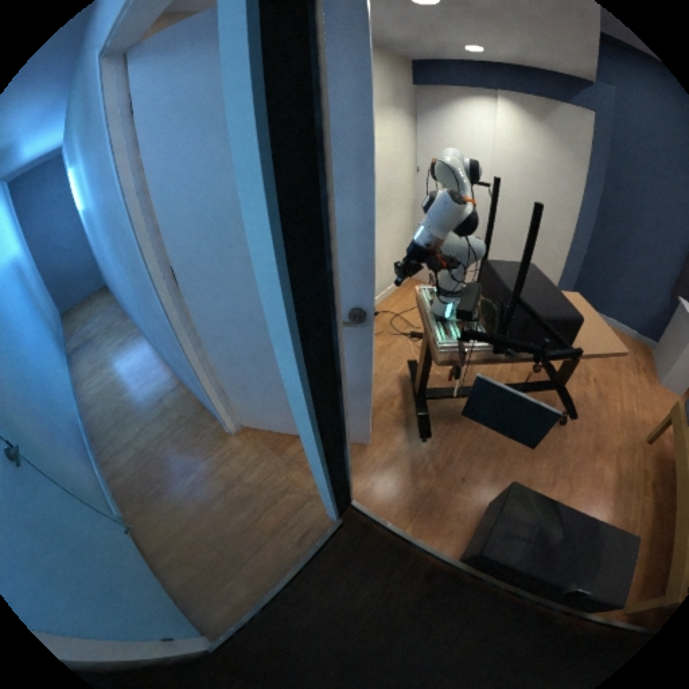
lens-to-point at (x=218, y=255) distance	96.0 centimeters
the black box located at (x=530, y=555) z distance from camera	80.5 centimeters
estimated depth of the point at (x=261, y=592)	101.9 centimeters
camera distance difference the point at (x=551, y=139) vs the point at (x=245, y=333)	23.0 centimeters
